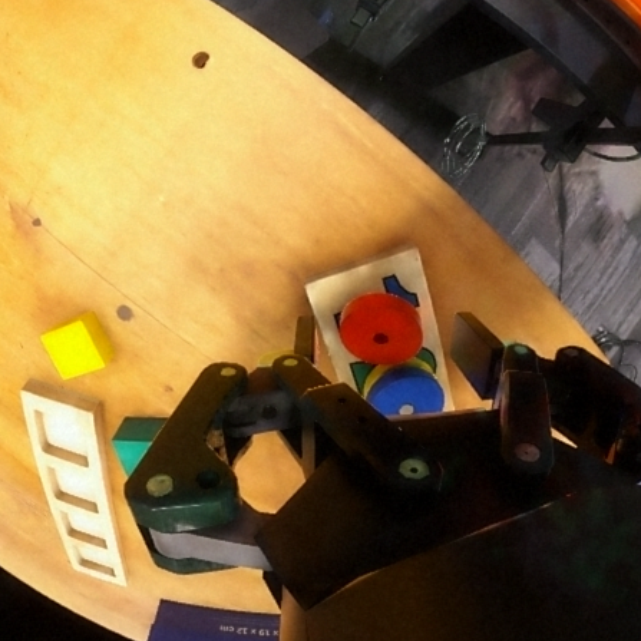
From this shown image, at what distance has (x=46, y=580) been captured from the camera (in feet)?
1.048

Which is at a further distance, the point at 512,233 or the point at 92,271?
the point at 512,233

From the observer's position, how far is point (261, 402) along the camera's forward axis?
4.55 inches

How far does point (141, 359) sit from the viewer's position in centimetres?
20.4

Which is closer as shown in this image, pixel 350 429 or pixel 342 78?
pixel 350 429

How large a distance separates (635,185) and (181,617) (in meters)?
1.567

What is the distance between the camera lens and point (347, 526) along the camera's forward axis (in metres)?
0.067

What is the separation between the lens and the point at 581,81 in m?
0.222

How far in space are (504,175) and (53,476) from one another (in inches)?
45.78

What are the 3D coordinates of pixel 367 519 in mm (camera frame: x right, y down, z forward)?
(9, 37, 68)

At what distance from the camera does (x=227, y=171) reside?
0.167 metres

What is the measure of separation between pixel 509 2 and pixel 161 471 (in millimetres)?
327

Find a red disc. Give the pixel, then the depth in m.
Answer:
[389, 331], 0.166 m

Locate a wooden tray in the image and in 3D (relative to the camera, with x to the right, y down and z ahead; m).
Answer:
(70, 458), at (-0.162, 0.097, 0.222)

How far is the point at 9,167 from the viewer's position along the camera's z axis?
0.517ft

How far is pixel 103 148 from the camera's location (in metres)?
0.159

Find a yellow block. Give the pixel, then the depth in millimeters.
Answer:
[83,336], 180 millimeters

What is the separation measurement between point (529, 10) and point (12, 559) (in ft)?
2.349

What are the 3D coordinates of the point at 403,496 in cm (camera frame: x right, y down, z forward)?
(1.5, 3.3, 6.9)

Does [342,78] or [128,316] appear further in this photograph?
[342,78]
